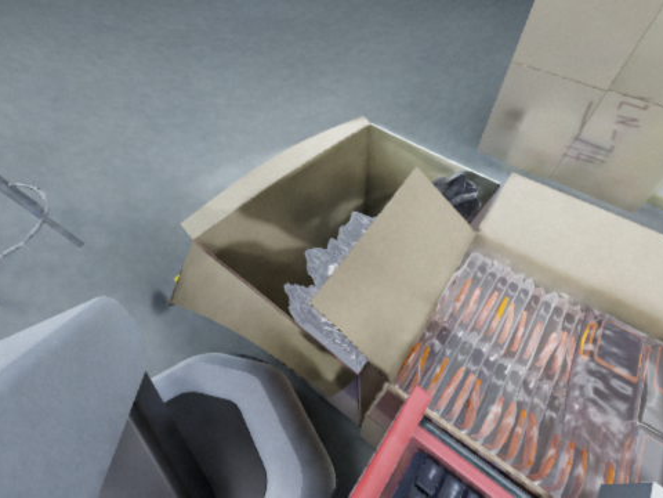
Please compare the clear plastic package near (x=618, y=378) and the spot at (x=258, y=464) and say which is nearer to the camera. Answer in JSON.
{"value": "clear plastic package near (x=618, y=378)"}
Please compare the spot at (x=627, y=216) and the spot at (x=384, y=471) and say which is nearer to the camera. Answer in JSON.
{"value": "spot at (x=384, y=471)"}
Please compare the spot at (x=73, y=414) and the spot at (x=151, y=280) and say which is nearer to the camera. Answer in JSON.
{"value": "spot at (x=73, y=414)"}
Please compare the spot at (x=120, y=353) and the spot at (x=162, y=202) and say which is nearer to the camera. Answer in JSON.
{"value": "spot at (x=120, y=353)"}
Can you measure the spot at (x=120, y=353) to the clear plastic package near (x=618, y=378) in centimetres? Answer in JSON.
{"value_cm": 70.5}
Checking: how far is the spot at (x=258, y=464) from the spot at (x=73, y=414) in centimetres? Answer in JSON.
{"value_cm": 42.0}
What distance is there between the spot at (x=162, y=202) and the spot at (x=627, y=216) in centimetres? Answer in JSON.
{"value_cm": 193.5}
